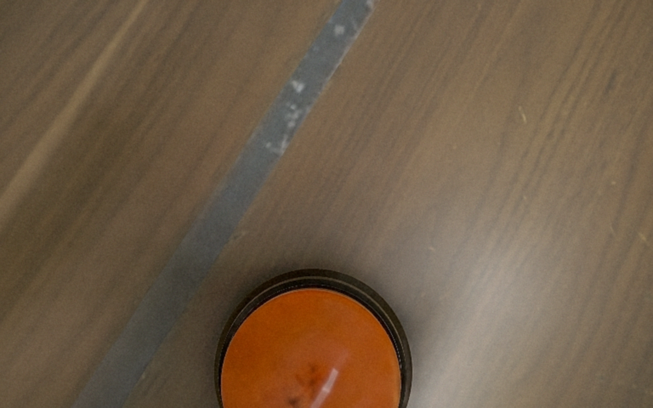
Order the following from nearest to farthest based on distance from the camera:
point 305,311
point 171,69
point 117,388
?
1. point 305,311
2. point 117,388
3. point 171,69

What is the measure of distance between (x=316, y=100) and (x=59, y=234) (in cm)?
14.4

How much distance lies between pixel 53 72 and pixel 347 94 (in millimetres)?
153

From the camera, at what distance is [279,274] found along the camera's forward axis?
20.3 centimetres

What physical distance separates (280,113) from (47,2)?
0.140 metres

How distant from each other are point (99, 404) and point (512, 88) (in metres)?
0.253

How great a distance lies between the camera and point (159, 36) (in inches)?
9.07

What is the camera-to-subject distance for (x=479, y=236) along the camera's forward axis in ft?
0.703

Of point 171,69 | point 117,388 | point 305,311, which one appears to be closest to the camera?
point 305,311

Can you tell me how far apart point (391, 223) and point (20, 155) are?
0.623ft

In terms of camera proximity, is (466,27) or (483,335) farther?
(466,27)

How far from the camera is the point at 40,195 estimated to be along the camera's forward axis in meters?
0.219

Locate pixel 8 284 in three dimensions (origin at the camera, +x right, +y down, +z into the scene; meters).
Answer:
(-0.155, 0.039, 0.213)

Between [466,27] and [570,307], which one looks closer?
[570,307]

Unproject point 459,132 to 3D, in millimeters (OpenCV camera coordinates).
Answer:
(67, -36, 222)

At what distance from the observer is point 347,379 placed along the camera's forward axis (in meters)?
0.164

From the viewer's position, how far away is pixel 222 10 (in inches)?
9.15

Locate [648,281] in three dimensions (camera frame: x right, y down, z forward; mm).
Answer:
(155, 37, 211)

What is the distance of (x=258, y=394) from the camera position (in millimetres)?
165

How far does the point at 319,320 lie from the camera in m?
0.171

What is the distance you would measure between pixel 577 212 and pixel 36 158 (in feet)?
0.892

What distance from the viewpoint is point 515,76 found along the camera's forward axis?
0.741 ft
